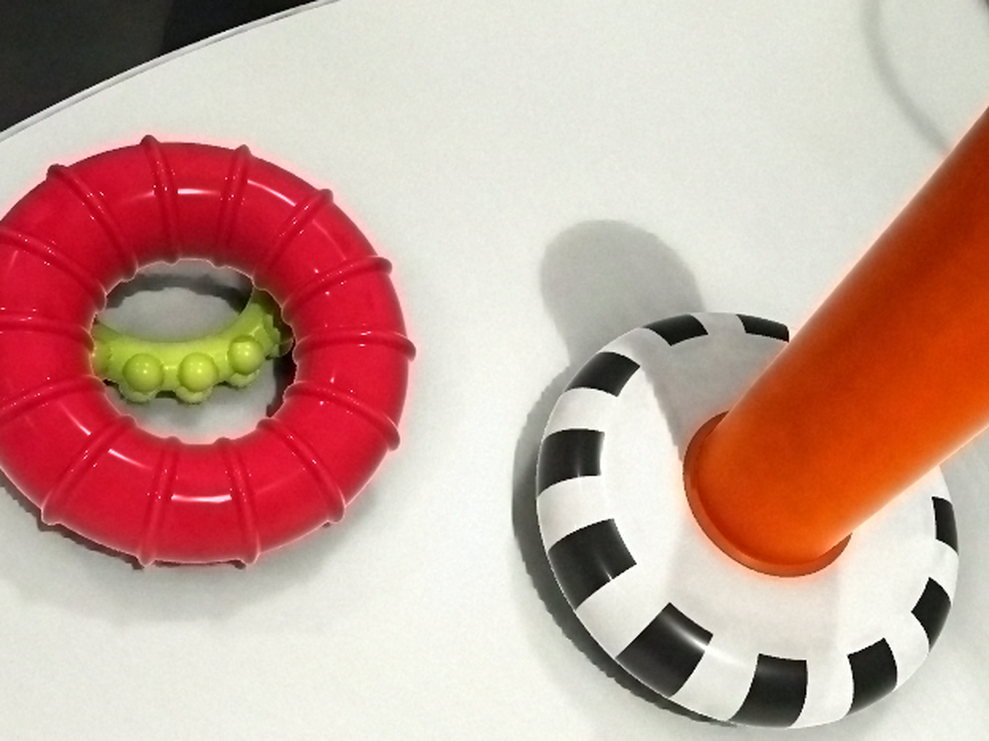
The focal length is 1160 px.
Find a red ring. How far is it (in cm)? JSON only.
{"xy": [7, 368], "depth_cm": 22.6}
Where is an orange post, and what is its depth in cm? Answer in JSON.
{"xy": [758, 567], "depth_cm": 25.8}
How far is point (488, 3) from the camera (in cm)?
34.9
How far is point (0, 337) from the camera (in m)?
0.227
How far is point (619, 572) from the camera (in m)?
0.248
